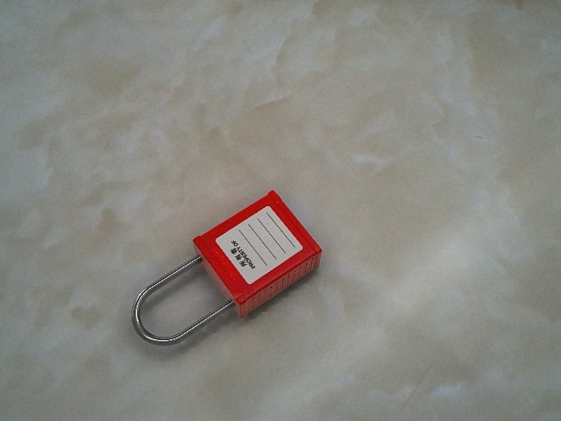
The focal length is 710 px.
**Question:** Of the surface at (503, 296) and the surface at (431, 39), which lies nearer to the camera?
**Answer:** surface at (503, 296)

**Question:** Q: distance between the surface at (461, 402) and the red padlock at (235, 260) in cm? Just the number.
**Answer:** 11.6

**Question:** In terms of distance from the camera, does the red padlock at (235, 260) exceed the surface at (131, 149)?
**Answer:** No.

